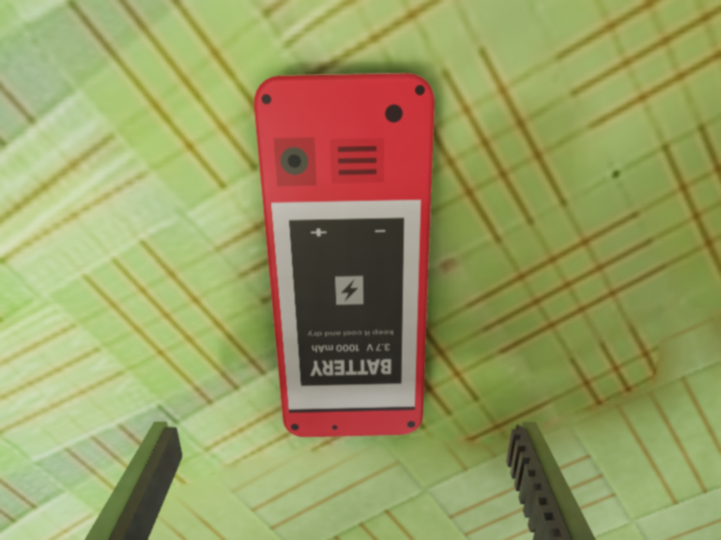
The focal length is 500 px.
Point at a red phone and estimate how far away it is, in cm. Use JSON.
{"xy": [346, 191], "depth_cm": 13.4}
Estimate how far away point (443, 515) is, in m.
0.195
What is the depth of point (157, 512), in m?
0.124
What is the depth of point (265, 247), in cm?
15.3
